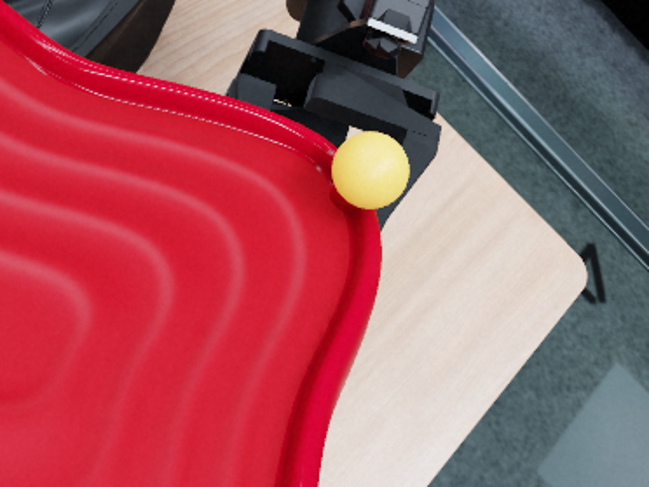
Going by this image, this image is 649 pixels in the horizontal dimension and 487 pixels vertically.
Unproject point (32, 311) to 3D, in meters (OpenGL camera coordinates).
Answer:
(-0.088, -0.020, -0.283)

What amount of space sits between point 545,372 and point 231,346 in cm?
134.7

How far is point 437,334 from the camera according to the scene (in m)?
0.74

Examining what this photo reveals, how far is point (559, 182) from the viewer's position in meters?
1.75

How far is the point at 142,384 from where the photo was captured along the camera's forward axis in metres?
0.28

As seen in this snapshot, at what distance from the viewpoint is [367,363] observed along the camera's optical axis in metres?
0.71

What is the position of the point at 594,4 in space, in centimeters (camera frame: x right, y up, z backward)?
(60.6, 53.7, -198.8)

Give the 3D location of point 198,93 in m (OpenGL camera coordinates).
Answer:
(-0.052, 0.062, -0.377)

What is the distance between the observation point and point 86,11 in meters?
0.64

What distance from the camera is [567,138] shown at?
5.915 ft

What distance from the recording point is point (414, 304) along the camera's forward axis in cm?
74.2

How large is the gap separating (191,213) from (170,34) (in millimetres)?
464

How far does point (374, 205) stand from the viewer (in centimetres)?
35.8

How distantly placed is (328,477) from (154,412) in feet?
1.34

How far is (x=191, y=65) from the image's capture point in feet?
2.50
